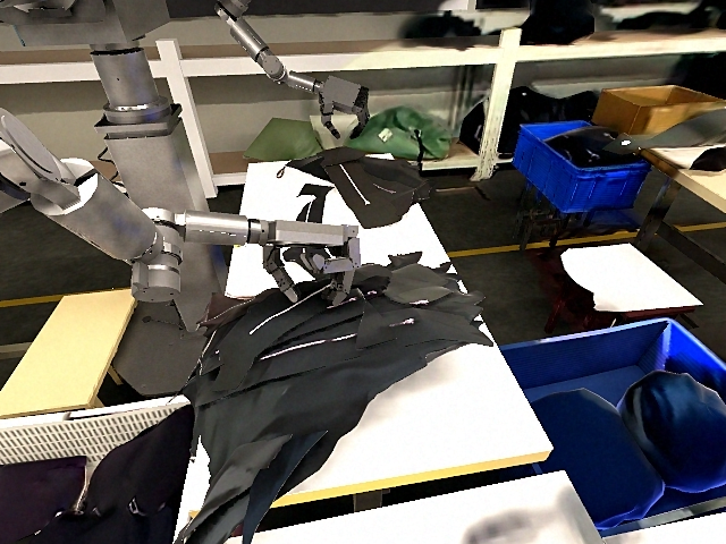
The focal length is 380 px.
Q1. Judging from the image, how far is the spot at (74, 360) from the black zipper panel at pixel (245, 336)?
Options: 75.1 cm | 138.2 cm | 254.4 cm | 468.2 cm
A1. 75.1 cm

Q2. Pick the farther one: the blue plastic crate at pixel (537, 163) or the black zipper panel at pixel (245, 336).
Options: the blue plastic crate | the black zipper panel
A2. the blue plastic crate

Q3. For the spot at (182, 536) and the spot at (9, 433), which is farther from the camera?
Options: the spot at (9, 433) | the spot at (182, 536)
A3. the spot at (9, 433)

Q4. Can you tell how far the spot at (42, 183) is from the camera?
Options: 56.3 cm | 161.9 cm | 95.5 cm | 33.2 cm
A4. 33.2 cm

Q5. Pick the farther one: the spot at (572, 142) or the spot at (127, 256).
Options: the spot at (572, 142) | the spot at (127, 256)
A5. the spot at (572, 142)

